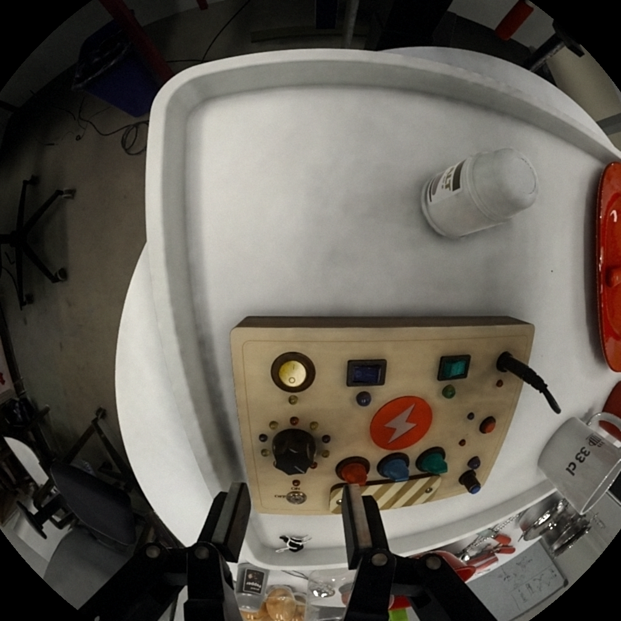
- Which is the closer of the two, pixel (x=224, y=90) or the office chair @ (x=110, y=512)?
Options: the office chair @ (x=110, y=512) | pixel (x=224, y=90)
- pixel (x=224, y=90)
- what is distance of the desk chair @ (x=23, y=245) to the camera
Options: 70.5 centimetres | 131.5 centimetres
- 70.5 centimetres
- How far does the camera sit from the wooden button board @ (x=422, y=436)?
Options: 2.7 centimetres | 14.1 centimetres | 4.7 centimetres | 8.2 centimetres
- 14.1 centimetres
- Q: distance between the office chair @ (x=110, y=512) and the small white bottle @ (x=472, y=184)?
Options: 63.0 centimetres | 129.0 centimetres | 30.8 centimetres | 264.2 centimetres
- 129.0 centimetres
